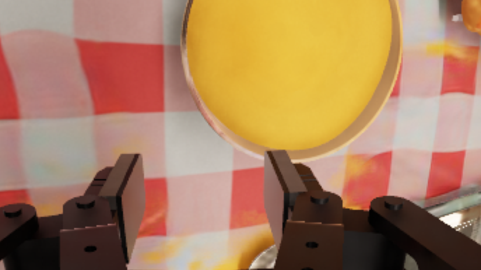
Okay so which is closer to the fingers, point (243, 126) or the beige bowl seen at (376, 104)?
Point (243, 126).
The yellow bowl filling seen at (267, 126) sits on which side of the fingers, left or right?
Pretty sure it's right.
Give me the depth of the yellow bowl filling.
Approximately 22.0 cm.
